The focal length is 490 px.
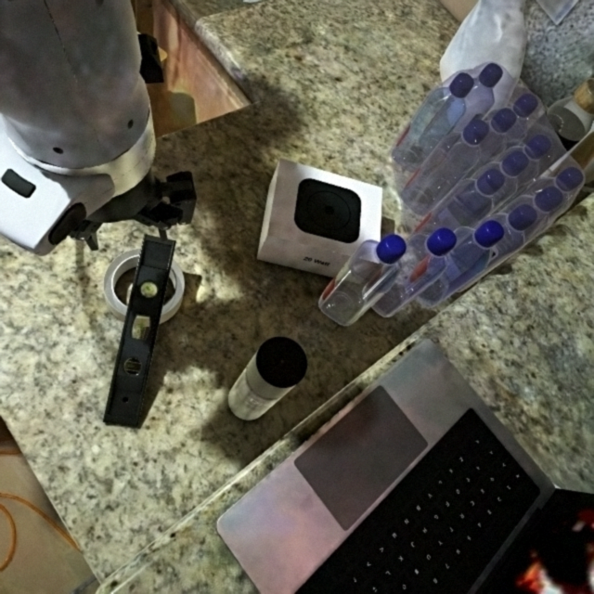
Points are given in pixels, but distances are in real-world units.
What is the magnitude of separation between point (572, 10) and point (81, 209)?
104.8 centimetres

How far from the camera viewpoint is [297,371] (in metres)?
0.468

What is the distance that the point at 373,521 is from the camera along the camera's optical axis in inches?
18.50

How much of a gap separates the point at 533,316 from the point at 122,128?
0.570 meters

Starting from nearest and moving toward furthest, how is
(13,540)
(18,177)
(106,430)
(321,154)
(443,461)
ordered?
(18,177), (443,461), (106,430), (321,154), (13,540)

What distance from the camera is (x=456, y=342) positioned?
1.965ft

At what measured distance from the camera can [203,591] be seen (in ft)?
1.379

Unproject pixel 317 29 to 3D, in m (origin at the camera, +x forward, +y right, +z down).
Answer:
(0.952, 0.041, -0.525)

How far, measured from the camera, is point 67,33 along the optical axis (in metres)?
0.204

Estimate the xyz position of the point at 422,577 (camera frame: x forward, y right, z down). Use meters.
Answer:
(0.463, 0.120, 0.267)

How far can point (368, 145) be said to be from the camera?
86.3 cm

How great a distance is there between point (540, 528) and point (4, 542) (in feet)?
4.035

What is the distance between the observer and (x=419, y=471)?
19.78 inches

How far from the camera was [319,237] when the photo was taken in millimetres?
669

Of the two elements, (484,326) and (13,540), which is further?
(13,540)

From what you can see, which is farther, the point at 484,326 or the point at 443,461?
the point at 484,326

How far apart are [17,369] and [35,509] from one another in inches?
33.95
